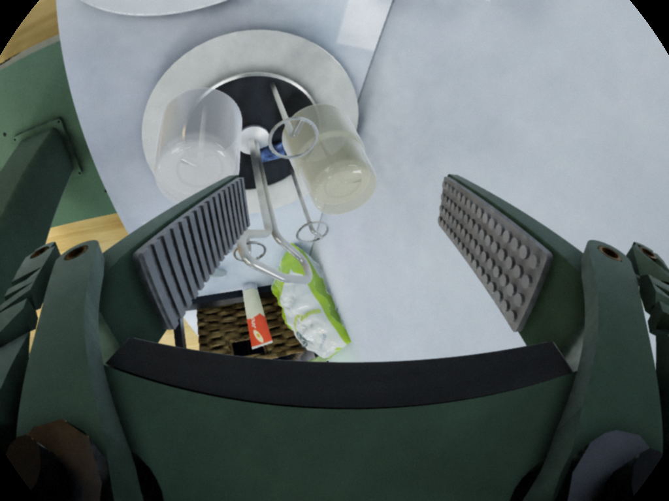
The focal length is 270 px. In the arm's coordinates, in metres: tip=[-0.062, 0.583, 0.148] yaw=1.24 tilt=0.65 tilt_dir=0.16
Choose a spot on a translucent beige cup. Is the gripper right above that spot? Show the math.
Translucent beige cup: at (329, 166)
Where the gripper would land: (273, 54)
Gap right in the picture ≈ 0.020 m
Gap up in the picture ≈ -0.069 m
Picture right, in the arm's axes = (cos(yaw), sin(yaw)) = (cos(1.24), sin(1.24)) = (0.325, 0.946)
Picture up, in the arm's axes = (-sin(yaw), cos(yaw)) = (-0.946, 0.325)
Move = gap right × picture right + gap up × picture up = 0.020 × (0.325, 0.946) + (-0.069) × (-0.946, 0.325) = (0.072, -0.004) m
New position = tip + move = (-0.062, 0.583) + (0.072, -0.004) = (0.010, 0.579) m
Length of the move = √(0.072² + (-0.004)²) = 0.072 m
Lined up (within 0.02 m)? 0.072 ≥ 0.02, so no
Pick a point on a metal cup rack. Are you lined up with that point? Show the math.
Metal cup rack: at (266, 124)
Where the gripper would land: (273, 54)
Gap right in the picture ≈ -0.023 m
Gap up in the picture ≈ -0.085 m
Picture right, in the arm's axes = (cos(yaw), sin(yaw)) = (cos(1.24), sin(1.24)) = (0.325, 0.946)
Picture up, in the arm's axes = (-sin(yaw), cos(yaw)) = (-0.946, 0.325)
Move = gap right × picture right + gap up × picture up = -0.023 × (0.325, 0.946) + (-0.085) × (-0.946, 0.325) = (0.073, -0.049) m
New position = tip + move = (-0.062, 0.583) + (0.073, -0.049) = (0.011, 0.534) m
Length of the move = √(0.073² + (-0.049)²) = 0.088 m
Lined up (within 0.02 m)? 0.088 ≥ 0.02, so no
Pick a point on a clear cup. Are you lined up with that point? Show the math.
Clear cup: at (185, 137)
Where the gripper would land: (273, 54)
Gap right in the picture ≈ -0.080 m
Gap up in the picture ≈ 0.000 m
Picture right, in the arm's axes = (cos(yaw), sin(yaw)) = (cos(1.24), sin(1.24)) = (0.325, 0.946)
Picture up, in the arm's axes = (-sin(yaw), cos(yaw)) = (-0.946, 0.325)
Move = gap right × picture right + gap up × picture up = -0.080 × (0.325, 0.946) + 0.000 × (-0.946, 0.325) = (-0.026, -0.076) m
New position = tip + move = (-0.062, 0.583) + (-0.026, -0.076) = (-0.088, 0.507) m
Length of the move = √((-0.026)² + (-0.076)²) = 0.080 m
Lined up (within 0.02 m)? 0.080 ≥ 0.02, so no
